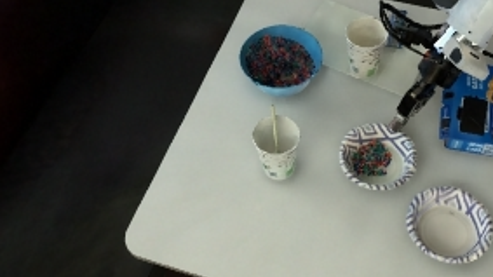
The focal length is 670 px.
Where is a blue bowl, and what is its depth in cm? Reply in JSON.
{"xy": [283, 30], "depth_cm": 145.1}
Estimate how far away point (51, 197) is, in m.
1.56
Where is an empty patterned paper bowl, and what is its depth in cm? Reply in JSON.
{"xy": [432, 225], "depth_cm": 121.3}
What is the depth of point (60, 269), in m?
1.45
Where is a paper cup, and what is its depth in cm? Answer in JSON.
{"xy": [363, 51], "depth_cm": 134.4}
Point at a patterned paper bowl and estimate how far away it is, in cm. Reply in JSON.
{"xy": [396, 143], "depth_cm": 130.8}
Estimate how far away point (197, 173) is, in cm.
130.0
